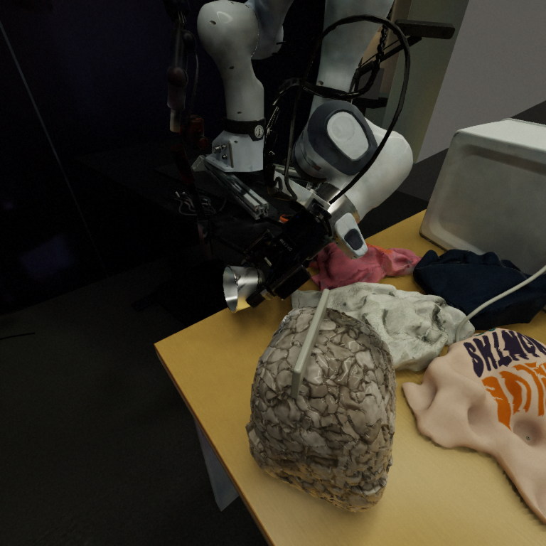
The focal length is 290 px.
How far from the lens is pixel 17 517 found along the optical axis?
86.1 cm

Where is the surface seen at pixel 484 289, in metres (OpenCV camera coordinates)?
(0.382, 0.030, 0.519)

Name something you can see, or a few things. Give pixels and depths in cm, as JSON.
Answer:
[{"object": "steel cup", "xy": [237, 277], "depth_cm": 44.6}, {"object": "white cord", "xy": [538, 272], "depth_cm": 45.7}]

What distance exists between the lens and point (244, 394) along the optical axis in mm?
417

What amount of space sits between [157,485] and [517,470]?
1.008 metres

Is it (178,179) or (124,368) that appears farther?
(124,368)

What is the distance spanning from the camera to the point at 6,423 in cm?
107.4

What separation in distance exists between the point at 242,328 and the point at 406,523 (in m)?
0.333

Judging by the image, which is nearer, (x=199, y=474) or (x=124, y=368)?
(x=199, y=474)

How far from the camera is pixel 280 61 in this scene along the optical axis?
185.5 cm

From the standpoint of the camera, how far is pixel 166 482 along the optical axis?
94.4 centimetres

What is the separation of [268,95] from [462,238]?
5.610ft

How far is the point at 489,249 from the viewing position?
0.647 metres

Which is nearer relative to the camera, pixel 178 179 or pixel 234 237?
pixel 234 237

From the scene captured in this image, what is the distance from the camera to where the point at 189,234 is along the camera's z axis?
2019 mm

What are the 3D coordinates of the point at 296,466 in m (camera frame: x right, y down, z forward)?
(0.021, 0.178, 0.264)

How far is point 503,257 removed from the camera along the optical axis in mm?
624

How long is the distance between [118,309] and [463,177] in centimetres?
161.5
